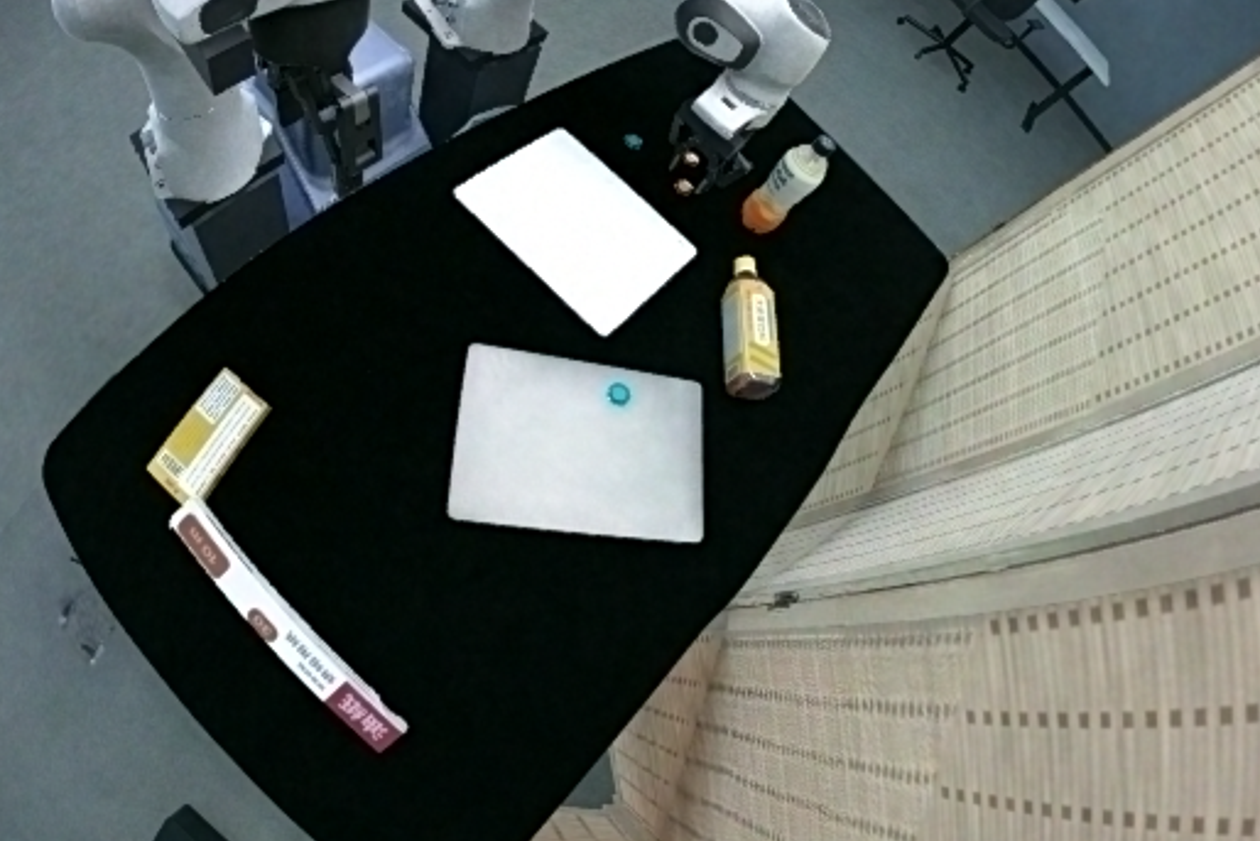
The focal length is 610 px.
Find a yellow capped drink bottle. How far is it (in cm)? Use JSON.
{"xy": [751, 366], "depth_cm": 78.8}
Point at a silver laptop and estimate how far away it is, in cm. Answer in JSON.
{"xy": [555, 467], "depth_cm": 68.6}
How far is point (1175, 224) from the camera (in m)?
0.671
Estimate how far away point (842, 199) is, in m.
1.085
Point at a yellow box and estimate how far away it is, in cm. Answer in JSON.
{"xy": [241, 410], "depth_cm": 54.4}
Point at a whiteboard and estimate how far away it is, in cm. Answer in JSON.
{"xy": [594, 236], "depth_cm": 81.8}
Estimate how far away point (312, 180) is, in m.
0.797
